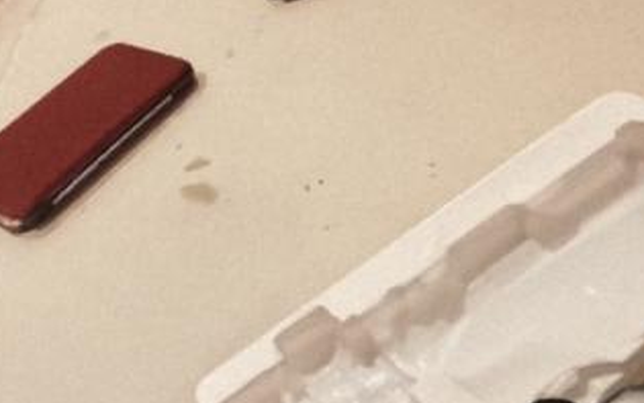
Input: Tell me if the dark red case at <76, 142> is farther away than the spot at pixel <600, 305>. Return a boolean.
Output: True
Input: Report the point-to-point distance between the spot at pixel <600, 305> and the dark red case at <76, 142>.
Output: 11.4 in
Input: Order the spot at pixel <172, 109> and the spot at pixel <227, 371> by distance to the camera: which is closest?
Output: The spot at pixel <227, 371>
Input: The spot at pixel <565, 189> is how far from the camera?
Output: 12.8 in
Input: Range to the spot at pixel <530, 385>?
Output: 11.2 in
